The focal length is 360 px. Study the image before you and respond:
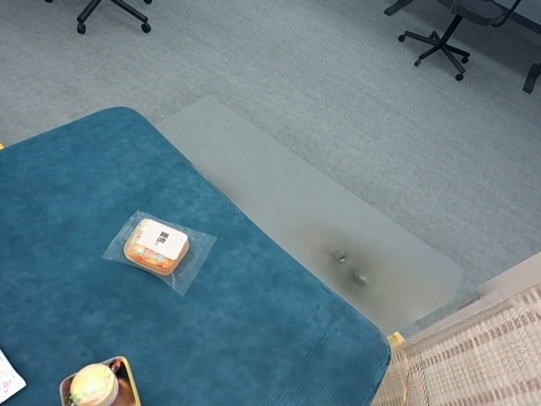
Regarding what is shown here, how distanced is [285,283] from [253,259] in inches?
2.61

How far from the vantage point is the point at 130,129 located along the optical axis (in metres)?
0.72

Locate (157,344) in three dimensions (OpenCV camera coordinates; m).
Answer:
(-0.155, 0.194, 0.499)

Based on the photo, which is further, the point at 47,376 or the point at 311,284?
the point at 311,284

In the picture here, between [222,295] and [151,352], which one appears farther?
[222,295]

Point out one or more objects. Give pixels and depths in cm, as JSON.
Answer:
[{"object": "bread", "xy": [187, 247], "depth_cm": 55.0}]

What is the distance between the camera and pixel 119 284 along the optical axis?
0.54 m

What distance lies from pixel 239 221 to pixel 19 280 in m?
0.34

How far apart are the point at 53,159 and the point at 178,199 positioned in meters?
0.23

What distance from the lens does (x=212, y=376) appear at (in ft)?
1.61

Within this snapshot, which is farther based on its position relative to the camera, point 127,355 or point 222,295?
point 222,295

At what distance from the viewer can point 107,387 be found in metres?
0.28

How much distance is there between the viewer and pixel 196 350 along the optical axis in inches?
19.93

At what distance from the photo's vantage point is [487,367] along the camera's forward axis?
480mm

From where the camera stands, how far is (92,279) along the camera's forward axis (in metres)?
0.53

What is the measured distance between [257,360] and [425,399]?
0.29 meters

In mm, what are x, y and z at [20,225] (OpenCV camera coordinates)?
(-379, 35, 552)

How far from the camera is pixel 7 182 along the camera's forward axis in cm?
59.0
